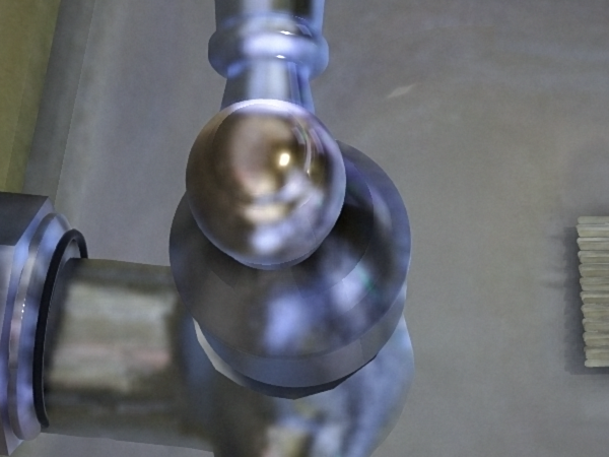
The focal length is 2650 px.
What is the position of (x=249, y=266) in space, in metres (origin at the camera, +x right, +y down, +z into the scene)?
(-0.007, 0.005, 0.323)

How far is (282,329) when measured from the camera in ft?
1.072

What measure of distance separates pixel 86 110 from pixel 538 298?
18.8 centimetres

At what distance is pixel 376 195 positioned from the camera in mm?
330

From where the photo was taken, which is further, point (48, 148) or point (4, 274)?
point (48, 148)

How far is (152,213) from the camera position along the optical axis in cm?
60.4

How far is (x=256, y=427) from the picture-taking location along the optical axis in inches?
13.71

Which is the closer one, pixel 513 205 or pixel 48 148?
pixel 48 148

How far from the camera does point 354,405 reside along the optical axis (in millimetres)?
349

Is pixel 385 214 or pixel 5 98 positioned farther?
pixel 5 98

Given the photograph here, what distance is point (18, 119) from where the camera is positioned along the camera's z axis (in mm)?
547

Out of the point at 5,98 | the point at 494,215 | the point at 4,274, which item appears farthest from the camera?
the point at 494,215

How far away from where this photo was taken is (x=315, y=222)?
12.11 inches

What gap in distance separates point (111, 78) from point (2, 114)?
33 mm

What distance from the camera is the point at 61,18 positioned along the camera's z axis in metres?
0.562

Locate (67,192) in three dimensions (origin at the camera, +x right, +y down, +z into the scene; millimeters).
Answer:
(-49, -7, 547)

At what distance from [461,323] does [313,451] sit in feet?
1.165

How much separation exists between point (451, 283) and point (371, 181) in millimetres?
376

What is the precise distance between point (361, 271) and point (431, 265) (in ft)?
1.258

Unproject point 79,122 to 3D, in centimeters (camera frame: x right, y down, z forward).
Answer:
(-4.7, -2.2, 55.4)

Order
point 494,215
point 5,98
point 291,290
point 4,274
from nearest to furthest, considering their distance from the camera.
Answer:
point 291,290, point 4,274, point 5,98, point 494,215

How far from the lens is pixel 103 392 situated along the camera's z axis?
1.194ft

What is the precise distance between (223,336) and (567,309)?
1.251 ft
